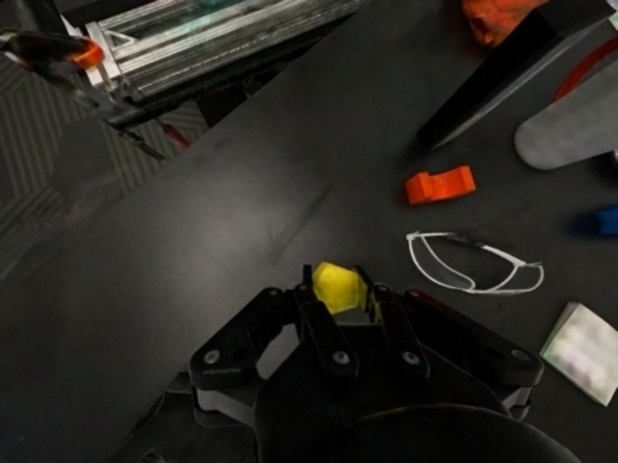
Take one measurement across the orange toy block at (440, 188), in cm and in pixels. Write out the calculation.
Real size ≈ 3.1 cm
Opposite edges: (438, 174), (442, 199)
Size in the image = √((442 - 438)² + (199 - 174)²) = 25 px
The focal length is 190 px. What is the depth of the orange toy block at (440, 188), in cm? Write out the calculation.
Depth = focal length × real size / size in the image = 190 × 3.1 / 25 = 23.6 cm
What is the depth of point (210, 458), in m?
0.16
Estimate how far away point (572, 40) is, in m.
0.13
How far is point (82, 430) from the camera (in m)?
0.18
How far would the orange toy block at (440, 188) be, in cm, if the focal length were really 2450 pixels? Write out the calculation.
Depth = focal length × real size / size in the image = 2450 × 3.1 / 25 = 303.8 cm
